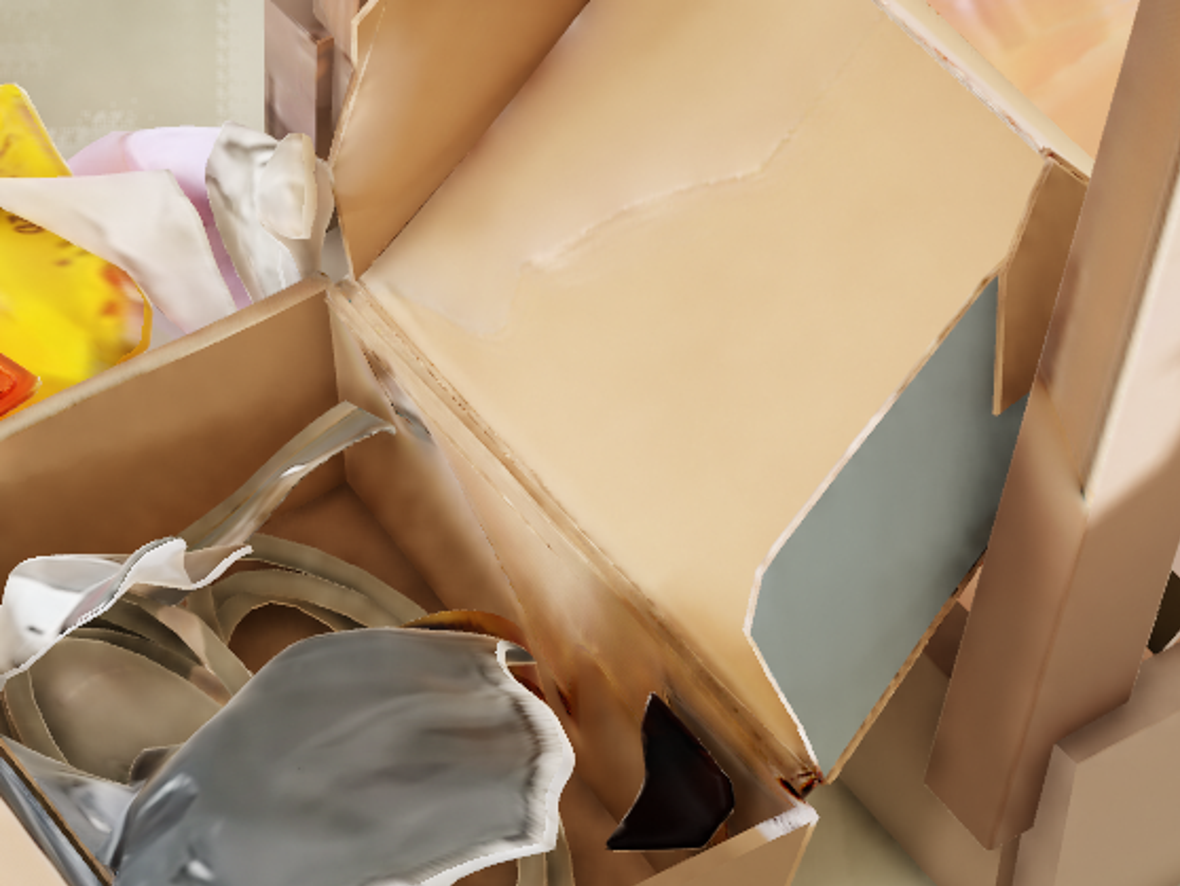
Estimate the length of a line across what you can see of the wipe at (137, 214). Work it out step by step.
True size ~ 3.8 cm
Opposite edges: (107, 260), (169, 169)
Size in the image = sqrt((169 - 107)**2 + (260 - 169)**2) = 110 px
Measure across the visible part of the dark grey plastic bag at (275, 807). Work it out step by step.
True size ~ 13.7 cm
Opposite edges: (111, 875), (539, 698)
Size in the image = sqrt((539 - 111)**2 + (875 - 698)**2) = 463 px
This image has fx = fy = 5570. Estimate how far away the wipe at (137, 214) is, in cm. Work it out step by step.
Distance = focal length * true size / size in the image = 5570 * 3.8 / 110 = 192.4 cm
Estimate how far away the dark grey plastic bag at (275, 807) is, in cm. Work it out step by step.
Distance = focal length * true size / size in the image = 5570 * 13.7 / 463 = 164.8 cm
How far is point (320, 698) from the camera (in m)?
1.653
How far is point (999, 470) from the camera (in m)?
1.653
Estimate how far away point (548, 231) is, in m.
1.776
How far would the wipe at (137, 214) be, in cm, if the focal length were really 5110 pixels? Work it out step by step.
Distance = focal length * true size / size in the image = 5110 * 3.8 / 110 = 176.5 cm
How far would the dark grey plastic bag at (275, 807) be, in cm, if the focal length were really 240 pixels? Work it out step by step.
Distance = focal length * true size / size in the image = 240 * 13.7 / 463 = 7.1 cm
